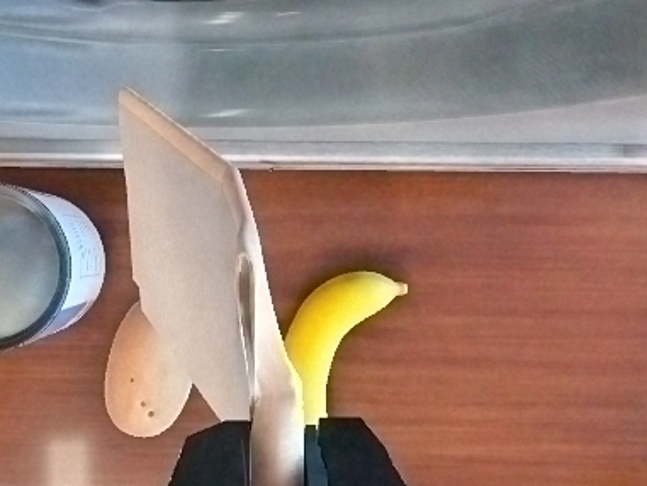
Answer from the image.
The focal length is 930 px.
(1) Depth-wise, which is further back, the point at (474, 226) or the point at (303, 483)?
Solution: the point at (474, 226)
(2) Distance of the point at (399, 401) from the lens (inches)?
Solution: ~16.5 inches
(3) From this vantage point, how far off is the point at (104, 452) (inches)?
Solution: ~16.0 inches
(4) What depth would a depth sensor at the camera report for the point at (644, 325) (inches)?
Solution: ~16.9 inches
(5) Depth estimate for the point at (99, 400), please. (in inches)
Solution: ~16.0 inches
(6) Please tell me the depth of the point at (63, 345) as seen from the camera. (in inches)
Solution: ~15.9 inches
